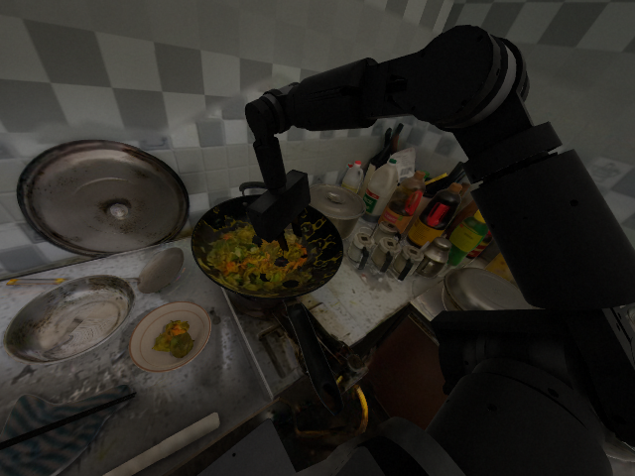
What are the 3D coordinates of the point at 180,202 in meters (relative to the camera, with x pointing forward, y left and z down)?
(0.683, 0.456, -0.114)

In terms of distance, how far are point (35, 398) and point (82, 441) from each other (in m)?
0.14

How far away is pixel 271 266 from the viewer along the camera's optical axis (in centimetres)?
56.5

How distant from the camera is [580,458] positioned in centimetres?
15.9

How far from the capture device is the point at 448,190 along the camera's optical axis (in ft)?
2.86

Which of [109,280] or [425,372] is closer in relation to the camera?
[109,280]

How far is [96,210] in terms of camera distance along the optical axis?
1.755 feet

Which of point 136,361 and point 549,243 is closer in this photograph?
point 549,243

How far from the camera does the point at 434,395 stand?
2.647ft

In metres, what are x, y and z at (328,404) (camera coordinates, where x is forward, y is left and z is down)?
(0.304, -0.011, 0.225)

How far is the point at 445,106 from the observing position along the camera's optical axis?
19.8 cm

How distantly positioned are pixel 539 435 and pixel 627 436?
9.1 centimetres

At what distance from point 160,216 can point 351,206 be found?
2.195 ft

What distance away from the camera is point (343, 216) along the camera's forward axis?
0.84m

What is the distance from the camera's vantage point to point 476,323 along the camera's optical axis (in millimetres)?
272

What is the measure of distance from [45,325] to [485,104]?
0.88 meters

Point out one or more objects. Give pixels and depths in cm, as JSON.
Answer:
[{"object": "black wok", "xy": [211, 232], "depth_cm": 54.9}, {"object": "round off-white dish", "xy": [155, 323], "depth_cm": 50.1}, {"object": "ladle", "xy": [160, 265], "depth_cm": 64.4}, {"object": "blue striped cloth", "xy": [38, 456], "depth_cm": 32.3}, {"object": "large steel pot lid", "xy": [105, 178], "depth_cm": 51.6}, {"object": "small white bottle", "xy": [351, 181], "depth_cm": 107.7}]

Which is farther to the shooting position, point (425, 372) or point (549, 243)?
point (425, 372)
